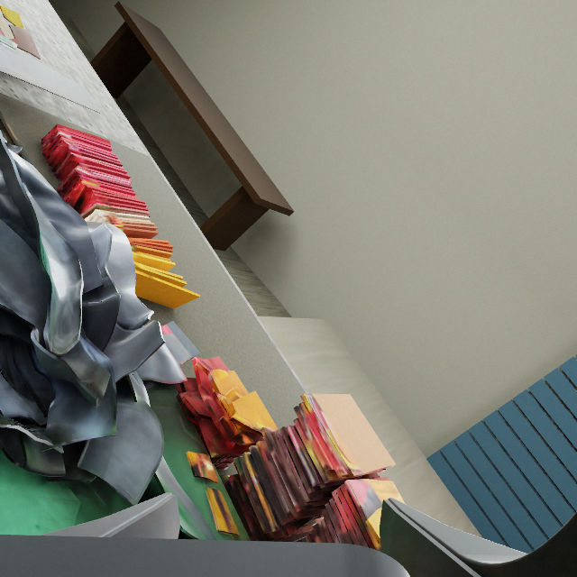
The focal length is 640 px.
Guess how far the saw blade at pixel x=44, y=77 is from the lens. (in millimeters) around 809 mm
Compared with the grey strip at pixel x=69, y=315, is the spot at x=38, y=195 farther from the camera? yes
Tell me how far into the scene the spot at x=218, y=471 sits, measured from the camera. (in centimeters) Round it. around 62 cm
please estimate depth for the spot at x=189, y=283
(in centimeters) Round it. around 84 cm
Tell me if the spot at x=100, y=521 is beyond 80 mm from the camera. yes
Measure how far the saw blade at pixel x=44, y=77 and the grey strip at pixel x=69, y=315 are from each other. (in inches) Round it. around 19 in
